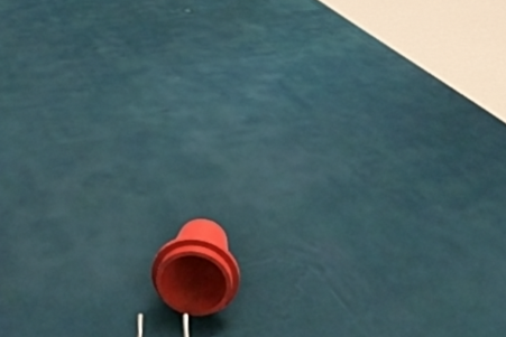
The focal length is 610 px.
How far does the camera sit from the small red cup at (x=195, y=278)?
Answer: 25.1 centimeters
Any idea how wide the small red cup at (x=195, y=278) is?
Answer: 3.4 centimeters
